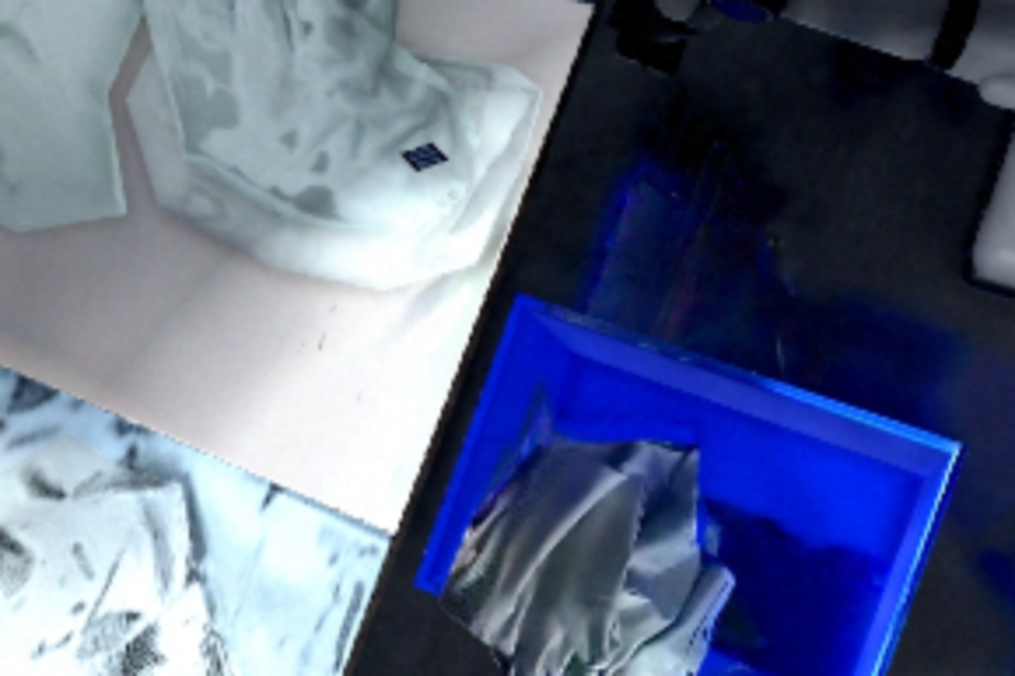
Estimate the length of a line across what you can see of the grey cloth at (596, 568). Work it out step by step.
Physical size ≈ 37.6 cm
Opposite edges: (476, 508), (716, 628)
Apparent size = √((716 − 476)² + (628 − 508)²) = 268 px
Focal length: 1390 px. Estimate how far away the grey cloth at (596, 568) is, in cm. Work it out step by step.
Depth = focal length × physical size / apparent size = 1390 × 37.6 / 268 = 195.0 cm
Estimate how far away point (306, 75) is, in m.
1.495
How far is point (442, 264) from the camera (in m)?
1.528
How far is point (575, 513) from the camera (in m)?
1.955
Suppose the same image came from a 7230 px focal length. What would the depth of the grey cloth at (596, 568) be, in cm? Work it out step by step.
Depth = focal length × physical size / apparent size = 7230 × 37.6 / 268 = 1014.4 cm
